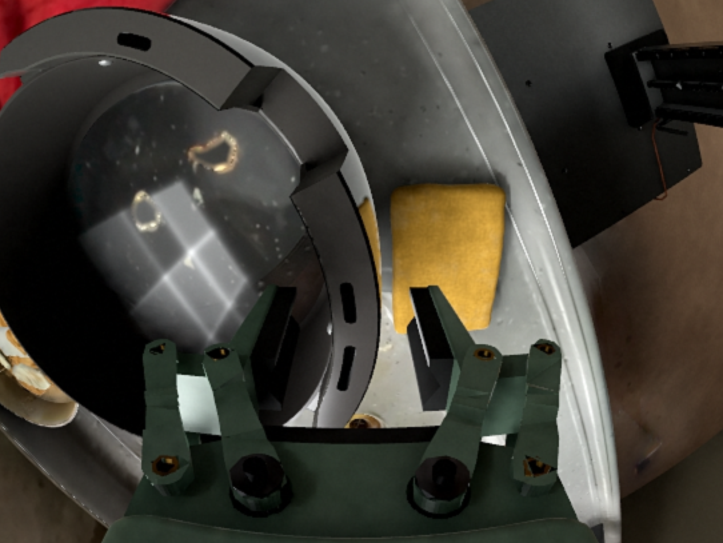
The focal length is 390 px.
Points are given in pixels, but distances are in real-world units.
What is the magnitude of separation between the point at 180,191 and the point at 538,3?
712mm

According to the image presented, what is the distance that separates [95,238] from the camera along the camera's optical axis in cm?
25.1

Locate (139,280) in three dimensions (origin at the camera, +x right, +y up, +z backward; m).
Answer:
(-0.168, -0.009, -0.265)

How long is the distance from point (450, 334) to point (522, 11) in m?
0.720

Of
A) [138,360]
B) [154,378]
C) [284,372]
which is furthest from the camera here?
[138,360]

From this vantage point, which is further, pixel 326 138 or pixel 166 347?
pixel 326 138

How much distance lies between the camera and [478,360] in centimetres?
10.1

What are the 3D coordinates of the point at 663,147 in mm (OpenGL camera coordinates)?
(680, 268, -667)

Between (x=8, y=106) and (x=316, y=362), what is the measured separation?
212 mm

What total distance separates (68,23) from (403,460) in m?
0.178

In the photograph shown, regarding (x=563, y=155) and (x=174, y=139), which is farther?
(x=563, y=155)

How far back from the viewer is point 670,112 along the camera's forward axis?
0.539 metres

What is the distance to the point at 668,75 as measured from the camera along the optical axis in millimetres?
517

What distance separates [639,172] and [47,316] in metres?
0.992

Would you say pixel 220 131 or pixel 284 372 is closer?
pixel 284 372

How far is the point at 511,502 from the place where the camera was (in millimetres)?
64

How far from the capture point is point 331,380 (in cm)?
16.3

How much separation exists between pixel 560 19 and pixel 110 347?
2.783ft

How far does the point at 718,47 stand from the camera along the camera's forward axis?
341mm

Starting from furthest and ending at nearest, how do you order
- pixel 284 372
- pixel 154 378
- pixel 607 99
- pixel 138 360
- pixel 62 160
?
1. pixel 607 99
2. pixel 138 360
3. pixel 62 160
4. pixel 284 372
5. pixel 154 378

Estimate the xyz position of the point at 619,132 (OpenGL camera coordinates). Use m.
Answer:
(0.539, 0.282, -0.659)

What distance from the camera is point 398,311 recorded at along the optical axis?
279 mm

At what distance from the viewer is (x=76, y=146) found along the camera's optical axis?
0.221m
